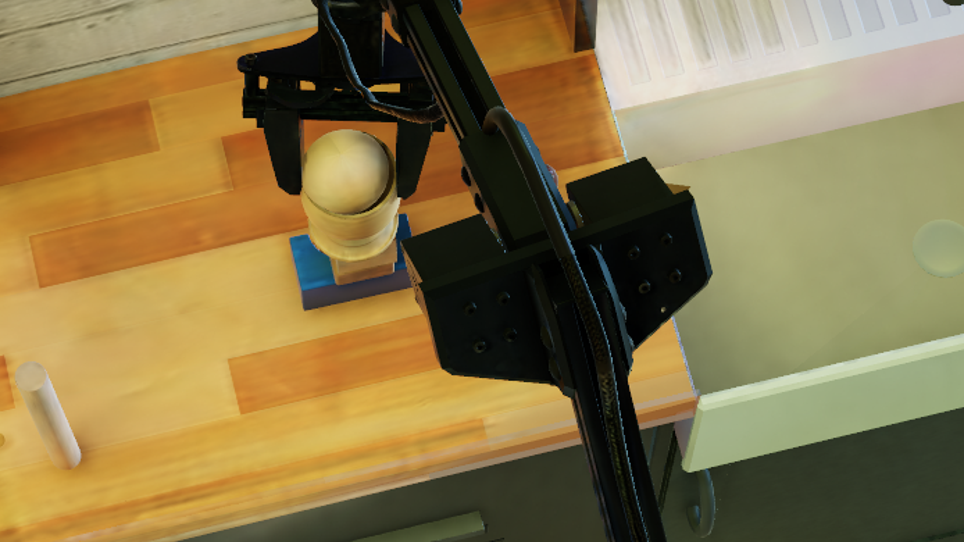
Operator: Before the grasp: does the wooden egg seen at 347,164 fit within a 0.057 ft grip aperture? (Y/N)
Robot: N
